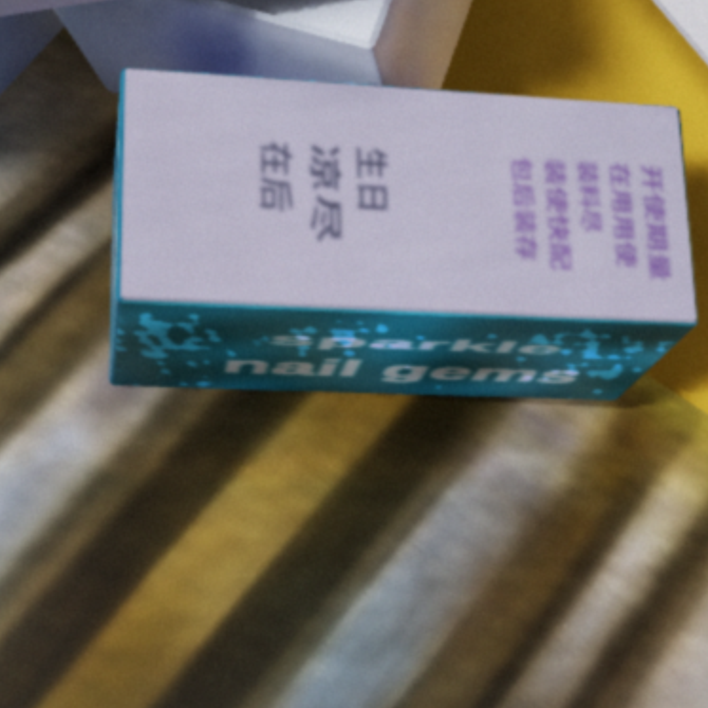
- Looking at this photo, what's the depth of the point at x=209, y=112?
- about 18.6 cm
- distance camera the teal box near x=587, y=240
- about 18.9 cm
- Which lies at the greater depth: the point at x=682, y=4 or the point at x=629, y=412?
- the point at x=629, y=412
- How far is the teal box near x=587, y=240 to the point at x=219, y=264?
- about 4.3 cm
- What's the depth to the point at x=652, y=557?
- about 20.8 cm
